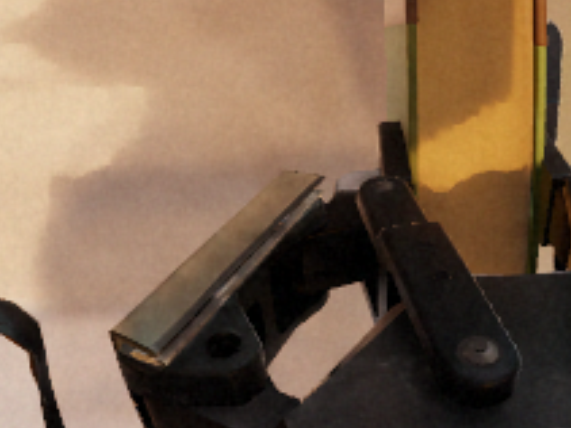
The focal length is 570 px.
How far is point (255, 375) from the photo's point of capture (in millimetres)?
85

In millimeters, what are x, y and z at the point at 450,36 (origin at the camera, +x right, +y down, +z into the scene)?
(40, -43, 131)

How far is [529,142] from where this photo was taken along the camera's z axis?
5.37 inches

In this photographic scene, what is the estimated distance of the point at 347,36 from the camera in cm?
36.2

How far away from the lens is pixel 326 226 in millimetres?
123

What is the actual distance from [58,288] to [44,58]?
15.0 cm

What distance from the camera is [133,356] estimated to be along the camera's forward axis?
0.084 m

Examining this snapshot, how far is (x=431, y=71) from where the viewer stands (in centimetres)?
13.4

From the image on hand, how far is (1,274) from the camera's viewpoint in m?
0.353

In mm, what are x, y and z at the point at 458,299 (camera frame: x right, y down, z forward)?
(26, 14, 84)

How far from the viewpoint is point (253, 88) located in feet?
1.173

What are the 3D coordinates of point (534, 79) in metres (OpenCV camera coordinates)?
(0.063, -0.033, 0.131)

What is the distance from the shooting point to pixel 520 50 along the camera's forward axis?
0.130 m

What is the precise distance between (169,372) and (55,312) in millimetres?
316
